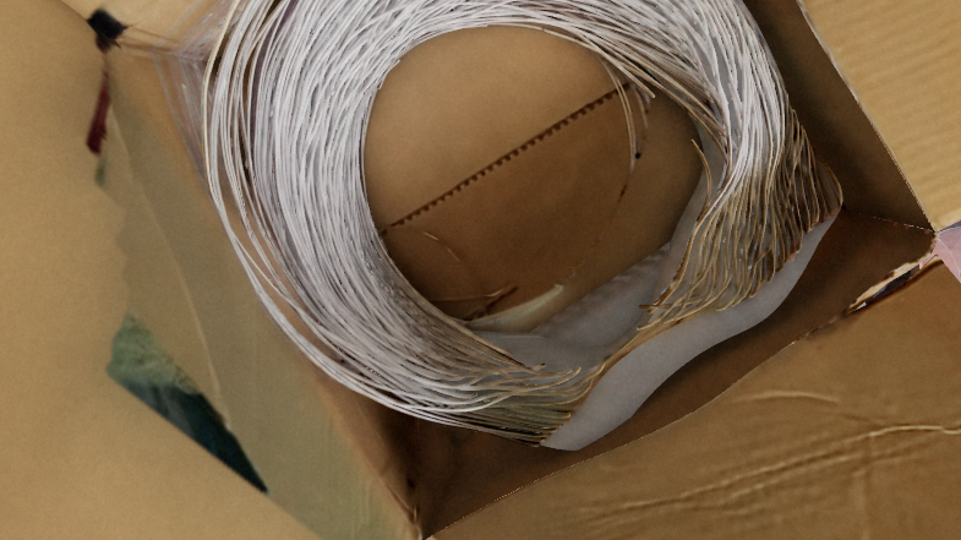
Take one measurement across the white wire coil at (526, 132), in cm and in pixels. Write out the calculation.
Actual span ≈ 29.3 cm
Edge pixels: (259, 293), (743, 2)
Apparent span = √((743 - 259)² + (293 - 2)²) = 565 px
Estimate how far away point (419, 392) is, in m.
0.33
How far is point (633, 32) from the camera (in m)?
0.37
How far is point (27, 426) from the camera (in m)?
0.24
